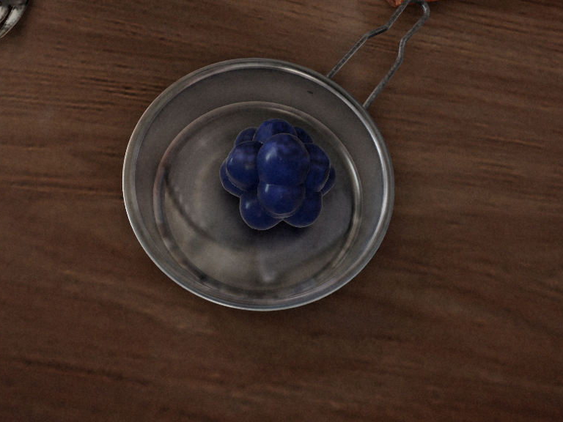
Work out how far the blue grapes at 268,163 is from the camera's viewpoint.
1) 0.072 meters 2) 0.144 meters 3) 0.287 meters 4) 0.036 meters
2)
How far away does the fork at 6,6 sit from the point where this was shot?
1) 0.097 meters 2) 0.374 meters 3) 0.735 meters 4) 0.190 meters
4)
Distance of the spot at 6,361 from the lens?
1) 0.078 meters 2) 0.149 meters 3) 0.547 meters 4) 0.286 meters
2)
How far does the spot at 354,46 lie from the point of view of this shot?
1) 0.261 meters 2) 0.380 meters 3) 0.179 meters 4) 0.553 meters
3)
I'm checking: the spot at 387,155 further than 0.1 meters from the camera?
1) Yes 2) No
1)
